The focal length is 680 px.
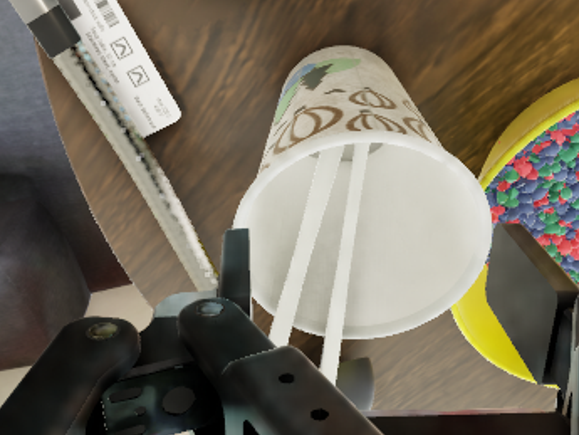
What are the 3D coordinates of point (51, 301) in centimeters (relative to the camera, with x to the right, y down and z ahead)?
(-38.3, 13.5, 108.3)

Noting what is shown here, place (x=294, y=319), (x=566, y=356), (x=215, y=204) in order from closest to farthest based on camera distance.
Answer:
1. (x=566, y=356)
2. (x=294, y=319)
3. (x=215, y=204)

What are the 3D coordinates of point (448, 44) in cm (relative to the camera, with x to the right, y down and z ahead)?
(7.2, -7.8, 31.1)

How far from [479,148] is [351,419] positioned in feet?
0.903

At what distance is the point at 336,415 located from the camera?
0.289 ft

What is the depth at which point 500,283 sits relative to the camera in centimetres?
16.3

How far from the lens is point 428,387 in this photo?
0.443 m

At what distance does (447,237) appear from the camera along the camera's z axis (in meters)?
0.260

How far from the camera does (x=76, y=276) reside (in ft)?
3.898

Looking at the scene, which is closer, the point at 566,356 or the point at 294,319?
the point at 566,356

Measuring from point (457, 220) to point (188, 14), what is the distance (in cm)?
14.8

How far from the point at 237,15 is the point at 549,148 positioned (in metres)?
0.151

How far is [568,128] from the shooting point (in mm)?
298

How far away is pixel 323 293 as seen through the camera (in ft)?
0.886

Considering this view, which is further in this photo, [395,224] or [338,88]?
[395,224]

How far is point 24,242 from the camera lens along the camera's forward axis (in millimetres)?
1043

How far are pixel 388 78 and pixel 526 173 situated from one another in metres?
0.084
